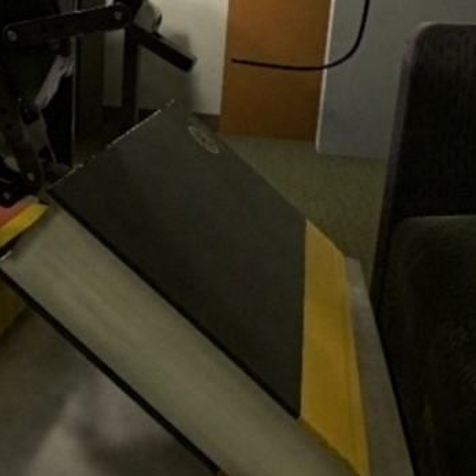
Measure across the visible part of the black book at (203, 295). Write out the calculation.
Actual span ≈ 15.8 cm
Edge pixels: (71, 172), (366, 448)
Span in the image = √((366 − 71)² + (448 − 172)²) = 404 px
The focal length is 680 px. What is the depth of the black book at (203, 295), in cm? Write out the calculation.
Depth = focal length × actual span / span in the image = 680 × 15.8 / 404 = 26.6 cm
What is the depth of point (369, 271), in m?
1.717
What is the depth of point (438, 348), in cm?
56.7
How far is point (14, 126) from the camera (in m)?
0.368
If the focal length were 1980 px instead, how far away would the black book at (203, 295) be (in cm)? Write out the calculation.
Depth = focal length × actual span / span in the image = 1980 × 15.8 / 404 = 77.4 cm
